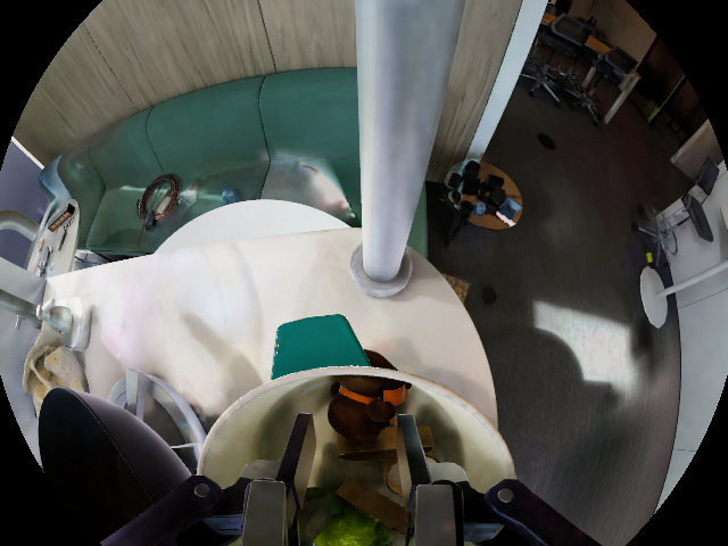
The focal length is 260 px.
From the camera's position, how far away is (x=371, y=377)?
0.365 feet

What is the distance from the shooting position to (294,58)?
0.85 metres

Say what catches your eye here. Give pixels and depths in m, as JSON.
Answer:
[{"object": "brown band", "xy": [364, 501], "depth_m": 0.092}]

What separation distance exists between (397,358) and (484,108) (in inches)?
53.29

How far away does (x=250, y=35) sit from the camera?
0.71 metres

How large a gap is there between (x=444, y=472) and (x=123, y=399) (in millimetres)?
255

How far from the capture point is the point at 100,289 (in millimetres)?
179

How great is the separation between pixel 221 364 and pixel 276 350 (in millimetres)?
110

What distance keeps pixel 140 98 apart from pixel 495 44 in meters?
1.89

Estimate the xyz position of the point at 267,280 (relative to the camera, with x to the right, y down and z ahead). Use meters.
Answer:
(-0.070, 0.005, 0.181)

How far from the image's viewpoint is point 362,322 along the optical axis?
0.17 meters

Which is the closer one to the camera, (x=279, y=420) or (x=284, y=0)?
(x=279, y=420)

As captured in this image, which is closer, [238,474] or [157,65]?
[238,474]

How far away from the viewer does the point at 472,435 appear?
0.308ft

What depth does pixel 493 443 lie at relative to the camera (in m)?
0.07

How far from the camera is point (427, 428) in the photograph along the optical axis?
0.12m

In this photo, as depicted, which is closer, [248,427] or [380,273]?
[248,427]

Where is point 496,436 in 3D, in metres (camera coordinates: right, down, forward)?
(0.046, 0.057, 0.070)
